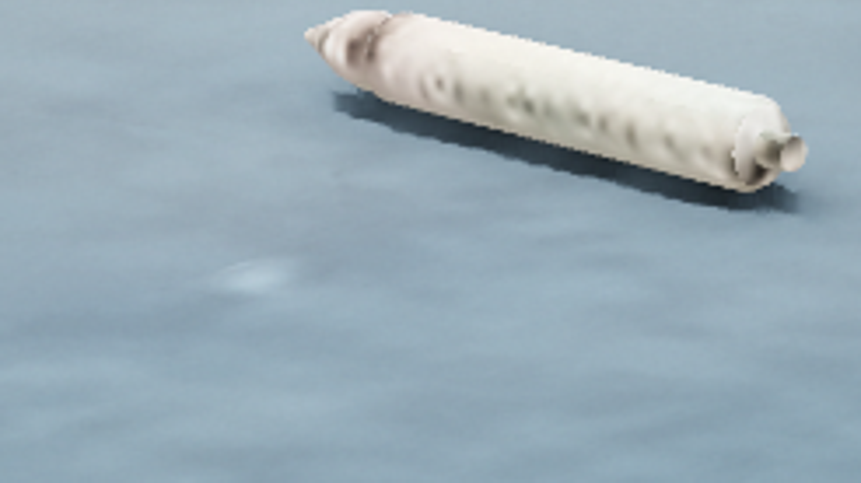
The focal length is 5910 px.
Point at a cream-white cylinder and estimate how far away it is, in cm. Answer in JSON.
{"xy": [425, 64], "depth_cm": 80.1}
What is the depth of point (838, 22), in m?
0.844
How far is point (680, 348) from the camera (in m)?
0.711
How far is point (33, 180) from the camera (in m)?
0.797
